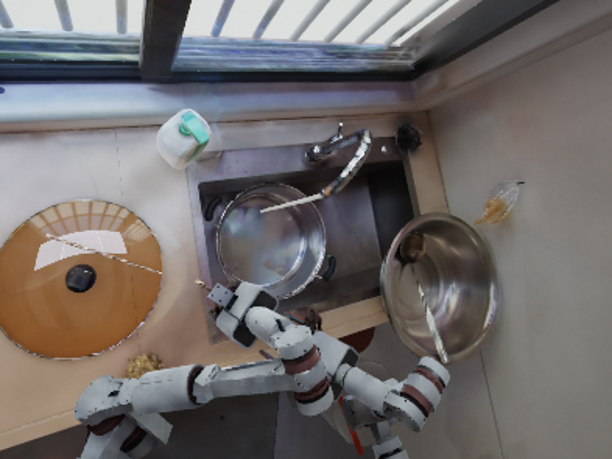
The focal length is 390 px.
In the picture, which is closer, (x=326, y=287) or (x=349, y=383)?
(x=349, y=383)

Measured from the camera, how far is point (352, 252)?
1.330m

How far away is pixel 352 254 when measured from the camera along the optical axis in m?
1.329

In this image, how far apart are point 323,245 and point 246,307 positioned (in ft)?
1.859

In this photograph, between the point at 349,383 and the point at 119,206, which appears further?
the point at 119,206

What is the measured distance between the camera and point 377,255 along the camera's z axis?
137.0 centimetres

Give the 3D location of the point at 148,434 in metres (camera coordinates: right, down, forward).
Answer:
(-0.248, 0.314, 0.678)

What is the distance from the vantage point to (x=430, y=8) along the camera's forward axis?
3.129ft

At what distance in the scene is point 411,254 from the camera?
1.157 meters

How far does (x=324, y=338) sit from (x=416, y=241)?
0.531 meters

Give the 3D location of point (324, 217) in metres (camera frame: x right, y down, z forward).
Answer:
(0.064, -0.055, 1.291)

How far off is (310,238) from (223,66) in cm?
58.4

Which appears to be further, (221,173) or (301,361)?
(221,173)

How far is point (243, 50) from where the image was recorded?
858 mm

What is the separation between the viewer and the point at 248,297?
2.073 ft

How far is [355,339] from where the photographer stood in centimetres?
183.2

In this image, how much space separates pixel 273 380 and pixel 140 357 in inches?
18.36
